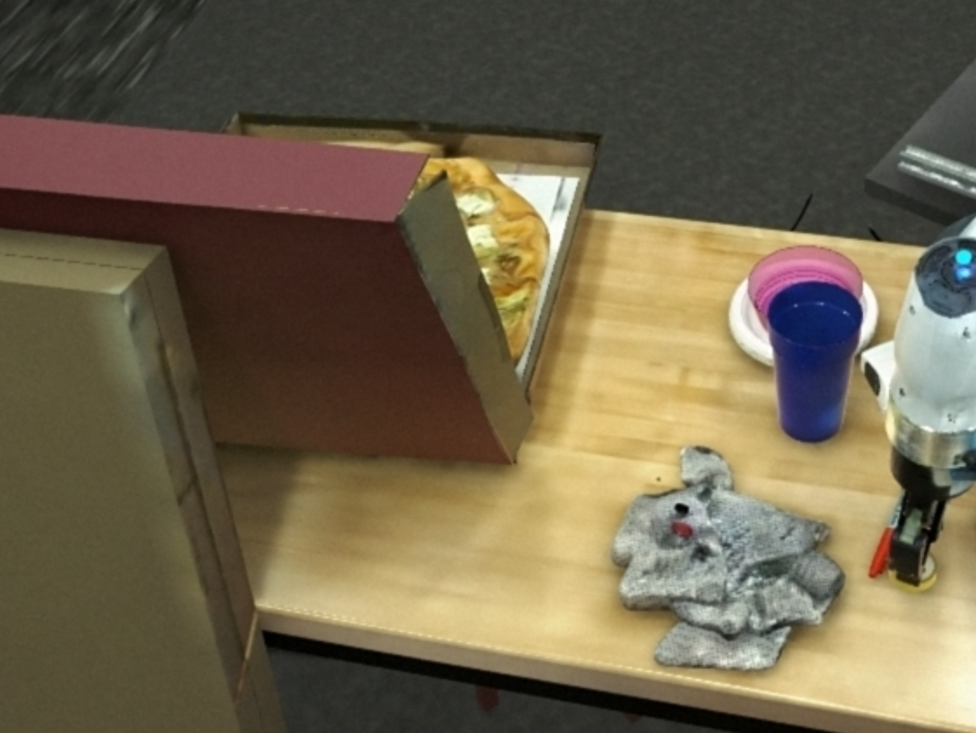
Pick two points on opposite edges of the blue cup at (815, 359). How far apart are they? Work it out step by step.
True span: about 16.3 cm
Opposite edges: (815, 280), (815, 442)
Span in pixels = 442 - 280 = 162 px
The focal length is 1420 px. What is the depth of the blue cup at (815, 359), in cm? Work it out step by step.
Depth = focal length * true span / span in pixels = 1420 * 16.3 / 162 = 142.9 cm
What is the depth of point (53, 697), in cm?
133.3
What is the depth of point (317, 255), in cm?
105.9
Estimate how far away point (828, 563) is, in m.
1.278
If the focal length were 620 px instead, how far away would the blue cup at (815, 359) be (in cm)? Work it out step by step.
Depth = focal length * true span / span in pixels = 620 * 16.3 / 162 = 62.4 cm
